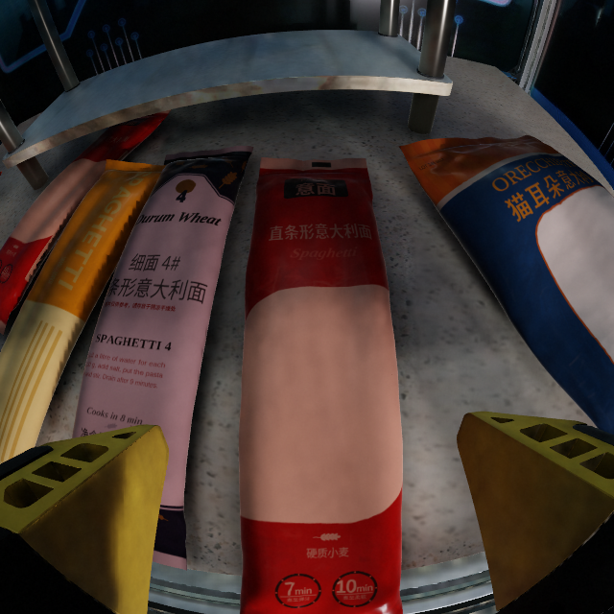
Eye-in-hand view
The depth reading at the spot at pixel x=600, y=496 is 3 cm.
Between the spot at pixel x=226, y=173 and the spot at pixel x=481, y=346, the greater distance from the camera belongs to the spot at pixel x=226, y=173.
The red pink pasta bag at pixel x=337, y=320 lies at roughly 16 cm from the camera.
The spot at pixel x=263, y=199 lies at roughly 20 cm from the camera.
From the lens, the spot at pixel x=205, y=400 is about 16 cm away.
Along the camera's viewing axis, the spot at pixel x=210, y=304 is 17 cm out.
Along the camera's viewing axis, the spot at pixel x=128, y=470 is 7 cm out.
